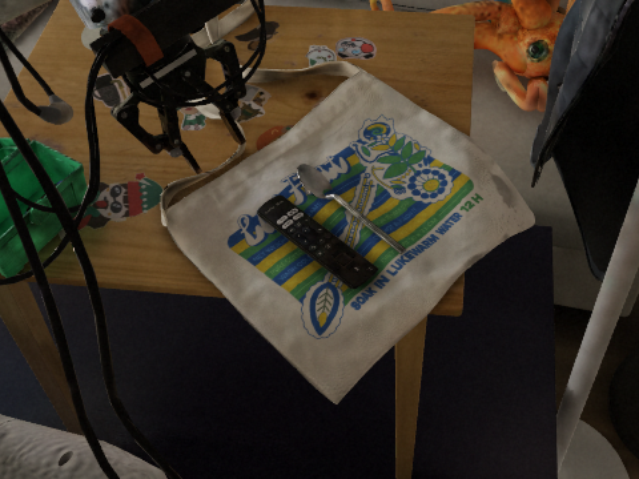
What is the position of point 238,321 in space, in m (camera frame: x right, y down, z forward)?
(-0.143, 0.145, 1.502)

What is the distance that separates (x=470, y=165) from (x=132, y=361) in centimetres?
75.8

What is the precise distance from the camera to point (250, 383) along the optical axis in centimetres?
142.1

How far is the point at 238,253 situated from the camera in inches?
36.03

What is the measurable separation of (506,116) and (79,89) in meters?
0.977

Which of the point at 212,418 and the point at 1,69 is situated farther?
the point at 1,69

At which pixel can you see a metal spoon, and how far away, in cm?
(313, 181), 95.8 cm

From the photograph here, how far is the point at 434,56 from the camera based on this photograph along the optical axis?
1.115 m

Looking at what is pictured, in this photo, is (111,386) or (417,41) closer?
(111,386)

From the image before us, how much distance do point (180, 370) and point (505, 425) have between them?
55.0 centimetres

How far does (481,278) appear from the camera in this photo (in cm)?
153.1

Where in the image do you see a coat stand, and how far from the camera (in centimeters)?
(574,450), 172.8 centimeters

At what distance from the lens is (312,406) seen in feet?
4.552

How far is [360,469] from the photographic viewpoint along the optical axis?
1.314m

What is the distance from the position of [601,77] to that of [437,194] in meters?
0.443

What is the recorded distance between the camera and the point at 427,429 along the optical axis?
134.9 centimetres

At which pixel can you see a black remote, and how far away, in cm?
(346, 266), 87.4 cm

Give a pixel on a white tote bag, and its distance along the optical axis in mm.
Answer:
(290,294), 875 mm

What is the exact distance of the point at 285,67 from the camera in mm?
1117

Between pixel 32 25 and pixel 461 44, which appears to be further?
pixel 32 25

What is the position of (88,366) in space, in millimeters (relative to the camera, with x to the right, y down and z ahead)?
(-396, 218, 1461)
